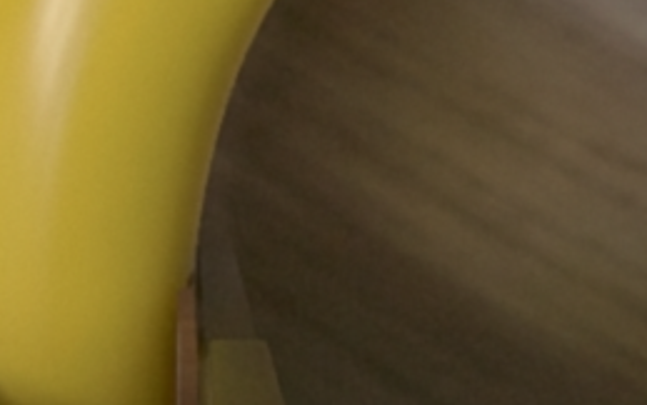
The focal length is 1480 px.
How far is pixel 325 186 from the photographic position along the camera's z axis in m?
0.252

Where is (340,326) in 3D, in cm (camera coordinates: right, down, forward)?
(0.3, 2.1, 25.6)

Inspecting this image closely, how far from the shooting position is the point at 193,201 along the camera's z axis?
18.2cm

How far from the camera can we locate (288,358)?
25.6cm

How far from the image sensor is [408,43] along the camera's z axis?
250mm

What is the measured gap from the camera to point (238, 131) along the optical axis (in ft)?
0.815

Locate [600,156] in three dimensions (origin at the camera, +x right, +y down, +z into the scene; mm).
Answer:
(46, -8, 257)

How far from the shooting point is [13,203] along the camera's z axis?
0.555 ft

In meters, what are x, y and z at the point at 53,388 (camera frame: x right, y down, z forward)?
(-0.032, 0.022, 0.173)

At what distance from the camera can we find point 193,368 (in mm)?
167

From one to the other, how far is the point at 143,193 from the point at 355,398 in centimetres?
9.6

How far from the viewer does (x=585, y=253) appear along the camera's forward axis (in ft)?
0.853

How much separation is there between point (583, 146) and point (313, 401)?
6.3cm

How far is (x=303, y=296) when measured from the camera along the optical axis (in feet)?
0.836
